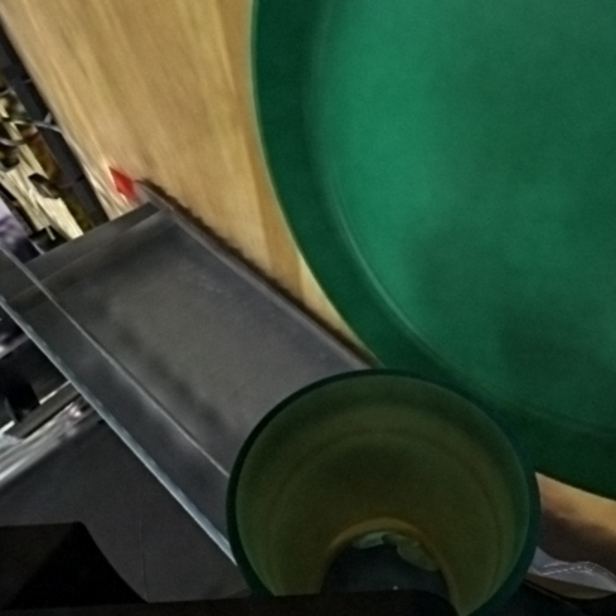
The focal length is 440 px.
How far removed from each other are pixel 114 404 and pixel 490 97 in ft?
0.731

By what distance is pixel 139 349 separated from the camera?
261mm

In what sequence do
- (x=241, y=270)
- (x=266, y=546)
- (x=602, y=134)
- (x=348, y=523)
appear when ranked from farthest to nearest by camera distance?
(x=241, y=270) > (x=348, y=523) > (x=266, y=546) > (x=602, y=134)

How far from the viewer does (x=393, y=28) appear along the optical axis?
11.7 cm

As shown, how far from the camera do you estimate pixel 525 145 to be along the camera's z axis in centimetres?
10.7

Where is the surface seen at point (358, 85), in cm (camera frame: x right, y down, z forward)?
(1.6, -6.6, 13.7)

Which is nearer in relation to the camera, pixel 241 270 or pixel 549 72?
pixel 549 72

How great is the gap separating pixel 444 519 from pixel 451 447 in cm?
3.5

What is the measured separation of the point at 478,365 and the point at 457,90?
104mm

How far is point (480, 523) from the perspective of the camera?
0.123 metres

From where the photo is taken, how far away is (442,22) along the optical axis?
0.350ft

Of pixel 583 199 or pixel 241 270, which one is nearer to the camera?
pixel 583 199

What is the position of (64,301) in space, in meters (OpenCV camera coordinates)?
(-0.143, -0.001, 0.281)

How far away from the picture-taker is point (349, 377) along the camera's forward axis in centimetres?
13.3

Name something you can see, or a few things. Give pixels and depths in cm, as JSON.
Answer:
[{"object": "dark green cup", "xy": [483, 483], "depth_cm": 12.1}, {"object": "gray bin", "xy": [164, 301], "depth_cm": 28.2}]

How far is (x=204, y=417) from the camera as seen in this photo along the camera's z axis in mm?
236

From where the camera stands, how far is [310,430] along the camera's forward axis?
0.447 ft

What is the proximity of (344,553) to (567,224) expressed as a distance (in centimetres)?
14.1
